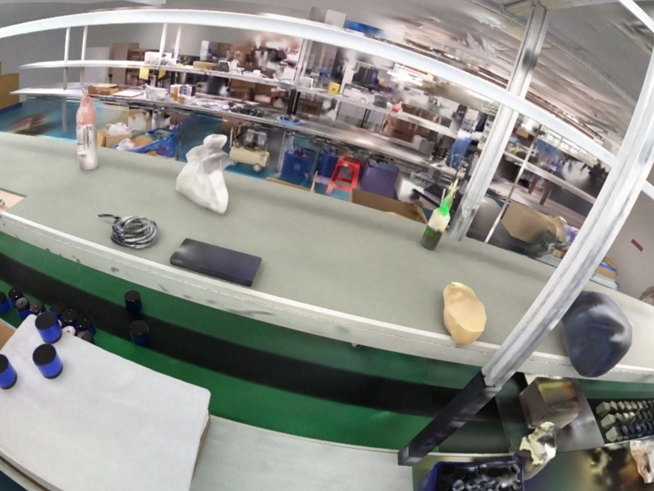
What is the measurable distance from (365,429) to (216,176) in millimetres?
764

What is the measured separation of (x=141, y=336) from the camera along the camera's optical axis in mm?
828

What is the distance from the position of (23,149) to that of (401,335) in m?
1.231

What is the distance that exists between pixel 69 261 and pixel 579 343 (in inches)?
63.49

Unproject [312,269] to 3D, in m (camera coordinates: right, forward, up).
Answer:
(-0.027, 0.595, -0.044)

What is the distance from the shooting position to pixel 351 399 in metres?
0.900

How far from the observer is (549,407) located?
80.0 centimetres

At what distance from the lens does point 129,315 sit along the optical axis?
0.923 meters

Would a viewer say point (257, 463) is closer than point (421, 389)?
Yes

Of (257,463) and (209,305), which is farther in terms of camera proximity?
(257,463)

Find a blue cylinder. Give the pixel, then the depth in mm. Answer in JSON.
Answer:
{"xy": [45, 329], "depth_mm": 504}

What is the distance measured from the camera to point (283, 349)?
3.275ft

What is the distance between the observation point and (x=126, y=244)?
50.2cm

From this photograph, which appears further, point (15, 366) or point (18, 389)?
point (15, 366)

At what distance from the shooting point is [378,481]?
0.680m

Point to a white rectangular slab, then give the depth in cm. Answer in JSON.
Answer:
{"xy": [103, 419], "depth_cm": 46.0}

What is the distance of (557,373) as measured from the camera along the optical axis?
567mm

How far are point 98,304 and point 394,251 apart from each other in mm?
958

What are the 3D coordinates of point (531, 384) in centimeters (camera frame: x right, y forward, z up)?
(72.2, 92.4, -48.2)

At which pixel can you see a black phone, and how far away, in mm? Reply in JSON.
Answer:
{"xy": [235, 264], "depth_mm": 525}

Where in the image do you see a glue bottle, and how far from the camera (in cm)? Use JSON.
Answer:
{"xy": [437, 229], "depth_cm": 75.0}

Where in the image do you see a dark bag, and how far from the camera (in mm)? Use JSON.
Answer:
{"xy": [599, 326], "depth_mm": 478}
